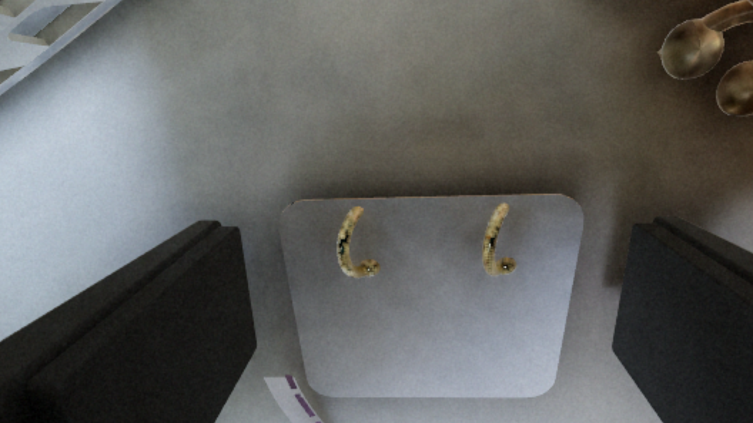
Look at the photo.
(1) Based on the wrist camera, what up or down move of the end effector aligns it with the surface at (498, 376) in centimeters? Digits only. Count up as positive.
Solution: -2.4
(2) How far is the surface at (742, 86) from the end of the gripper fingers in centimeters? Digits only.
Solution: 5.4
(3) Estimate the distance between the camera and the surface at (498, 376). (in centimeters) Digits only.
Solution: 9.4
